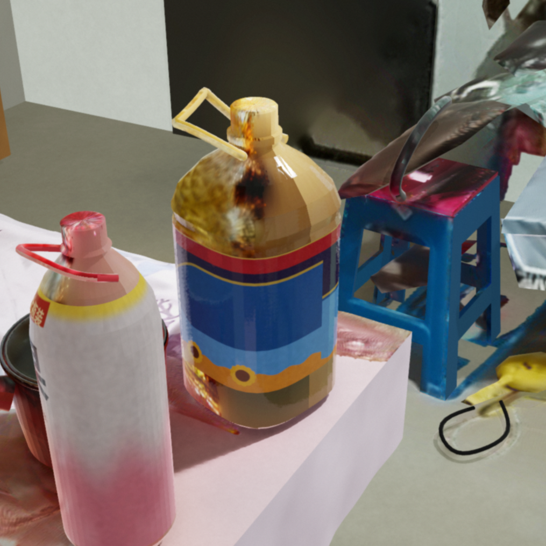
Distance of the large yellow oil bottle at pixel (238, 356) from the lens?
90.3 cm

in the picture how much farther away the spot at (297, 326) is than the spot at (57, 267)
27.5 cm

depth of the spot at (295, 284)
87.6 cm

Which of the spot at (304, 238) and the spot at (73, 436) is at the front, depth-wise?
The spot at (73, 436)

